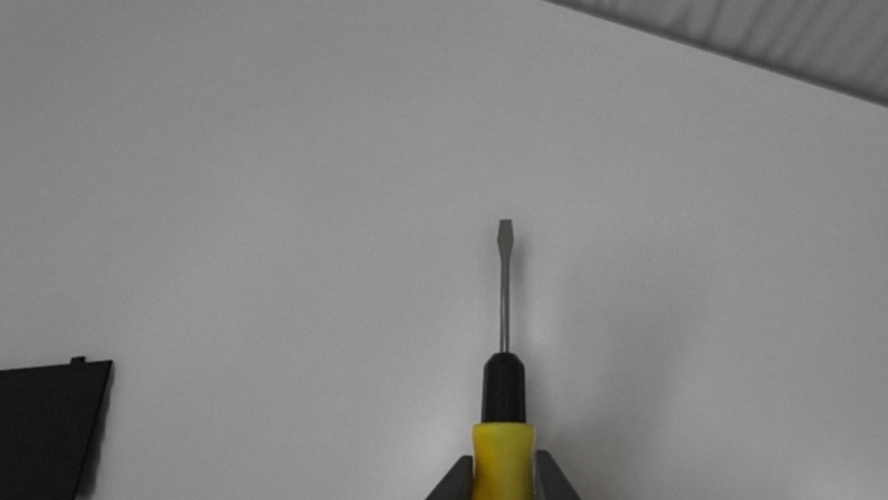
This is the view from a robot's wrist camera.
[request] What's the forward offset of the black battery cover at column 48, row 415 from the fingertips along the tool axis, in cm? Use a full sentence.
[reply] Along where the gripper points, the separation between its tips and the black battery cover at column 48, row 415 is 2.4cm.
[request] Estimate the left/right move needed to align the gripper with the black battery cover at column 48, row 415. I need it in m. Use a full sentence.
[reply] The left/right gap between the gripper fingers and the black battery cover at column 48, row 415 measures 0.154m left.
